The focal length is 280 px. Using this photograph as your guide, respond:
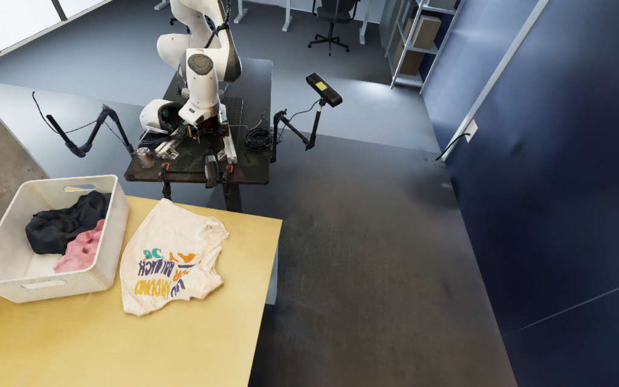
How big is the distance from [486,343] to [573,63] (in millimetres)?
1691

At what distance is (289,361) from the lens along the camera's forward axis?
5.005ft

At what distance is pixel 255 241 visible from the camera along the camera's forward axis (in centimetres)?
108.9

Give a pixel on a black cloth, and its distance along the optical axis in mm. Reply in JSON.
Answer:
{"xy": [47, 229], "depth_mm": 894}

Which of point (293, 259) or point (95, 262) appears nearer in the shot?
point (95, 262)

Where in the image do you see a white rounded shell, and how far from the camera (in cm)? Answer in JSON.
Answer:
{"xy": [158, 127], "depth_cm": 120.2}

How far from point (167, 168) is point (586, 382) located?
6.729 ft

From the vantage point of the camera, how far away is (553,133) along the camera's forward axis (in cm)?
158.8

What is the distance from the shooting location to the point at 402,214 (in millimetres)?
2307

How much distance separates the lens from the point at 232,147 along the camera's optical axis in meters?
1.27

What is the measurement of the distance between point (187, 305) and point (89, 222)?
474 millimetres

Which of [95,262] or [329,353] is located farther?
[329,353]

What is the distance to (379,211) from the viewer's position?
7.541ft

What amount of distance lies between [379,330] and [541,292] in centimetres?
90.3

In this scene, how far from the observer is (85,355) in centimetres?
78.9

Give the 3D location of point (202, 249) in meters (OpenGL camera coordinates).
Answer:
(-0.394, -0.205, -1.020)

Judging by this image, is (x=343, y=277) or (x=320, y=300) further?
(x=343, y=277)

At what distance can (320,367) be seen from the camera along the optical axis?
4.999 ft

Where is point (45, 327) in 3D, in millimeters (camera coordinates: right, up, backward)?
(-781, -397, -822)
